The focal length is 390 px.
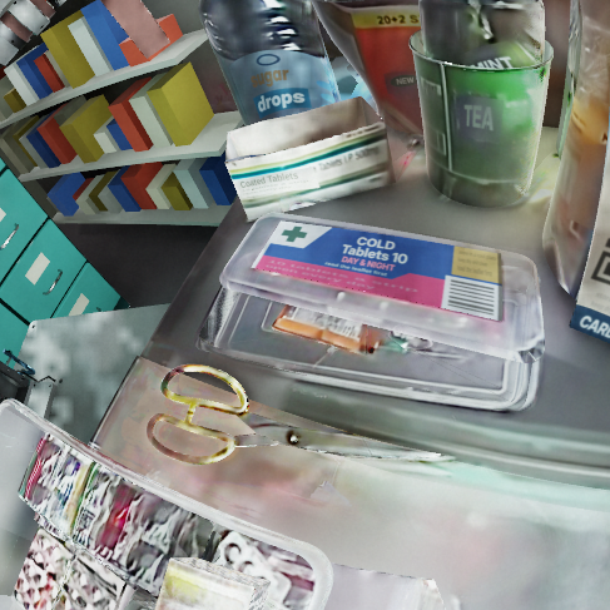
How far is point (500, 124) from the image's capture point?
24.1 cm

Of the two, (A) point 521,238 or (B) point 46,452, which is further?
(A) point 521,238

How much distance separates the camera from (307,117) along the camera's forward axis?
1.146 ft

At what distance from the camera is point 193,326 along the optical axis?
31.7cm

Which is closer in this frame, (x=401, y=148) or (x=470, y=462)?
(x=470, y=462)

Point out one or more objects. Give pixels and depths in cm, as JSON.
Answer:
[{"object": "scissors", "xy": [276, 431], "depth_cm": 24.5}, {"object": "white carton", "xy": [350, 145], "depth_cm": 31.8}, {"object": "labelled case", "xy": [291, 249], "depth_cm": 30.0}, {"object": "small medicine carton", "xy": [236, 608], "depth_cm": 11.9}]

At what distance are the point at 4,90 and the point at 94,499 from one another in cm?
164.0

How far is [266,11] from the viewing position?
294mm

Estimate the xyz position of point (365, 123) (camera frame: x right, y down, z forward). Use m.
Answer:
(0.063, -0.182, 0.366)

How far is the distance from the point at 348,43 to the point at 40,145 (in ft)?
4.73

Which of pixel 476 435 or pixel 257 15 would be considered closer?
pixel 476 435

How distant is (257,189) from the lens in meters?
0.35

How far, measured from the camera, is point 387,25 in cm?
28.6

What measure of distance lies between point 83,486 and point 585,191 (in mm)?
350

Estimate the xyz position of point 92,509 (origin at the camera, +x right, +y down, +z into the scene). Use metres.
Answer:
(-0.123, 0.123, 0.188)

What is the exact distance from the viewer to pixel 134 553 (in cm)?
16.9

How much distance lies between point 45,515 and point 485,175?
404 millimetres

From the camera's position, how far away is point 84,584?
185 millimetres
